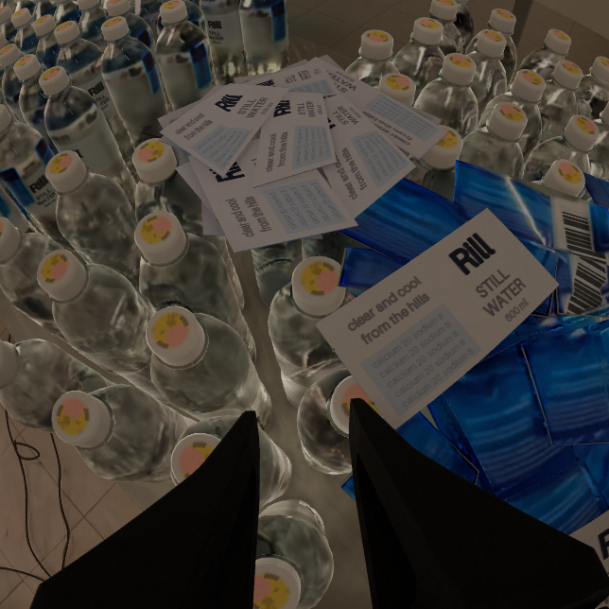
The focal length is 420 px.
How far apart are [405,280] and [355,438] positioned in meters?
0.097

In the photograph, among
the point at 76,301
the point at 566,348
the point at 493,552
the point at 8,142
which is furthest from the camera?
the point at 8,142

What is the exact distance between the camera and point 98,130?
0.360 meters

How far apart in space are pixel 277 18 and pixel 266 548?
525 millimetres

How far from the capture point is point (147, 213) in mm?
277

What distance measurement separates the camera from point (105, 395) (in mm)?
217

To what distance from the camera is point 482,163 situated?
293 millimetres

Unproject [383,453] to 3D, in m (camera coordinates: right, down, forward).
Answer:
(0.015, 0.028, 0.075)

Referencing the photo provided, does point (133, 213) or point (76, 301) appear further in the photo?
point (133, 213)

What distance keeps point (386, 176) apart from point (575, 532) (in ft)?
0.646

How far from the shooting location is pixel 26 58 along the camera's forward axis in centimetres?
31.5

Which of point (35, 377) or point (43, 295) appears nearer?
point (35, 377)

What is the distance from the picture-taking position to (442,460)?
0.170 metres

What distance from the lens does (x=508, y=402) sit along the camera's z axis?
0.167 metres

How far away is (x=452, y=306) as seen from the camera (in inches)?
6.94

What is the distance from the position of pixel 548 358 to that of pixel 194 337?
6.58 inches

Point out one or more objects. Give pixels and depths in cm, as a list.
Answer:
- labelled bottle [136, 89]: 38.8 cm
- unlabelled bottle [217, 368]: 22.7 cm

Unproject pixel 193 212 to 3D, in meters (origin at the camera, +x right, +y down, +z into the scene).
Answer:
(-0.079, -0.064, 0.285)
